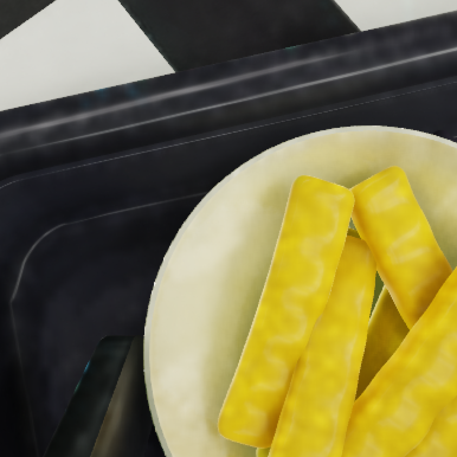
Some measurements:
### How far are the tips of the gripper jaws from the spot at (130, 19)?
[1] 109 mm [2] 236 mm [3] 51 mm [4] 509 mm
[1]

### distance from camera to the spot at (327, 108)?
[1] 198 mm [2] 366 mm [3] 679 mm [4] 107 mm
[4]

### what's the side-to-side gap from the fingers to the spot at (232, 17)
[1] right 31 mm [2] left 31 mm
[2]

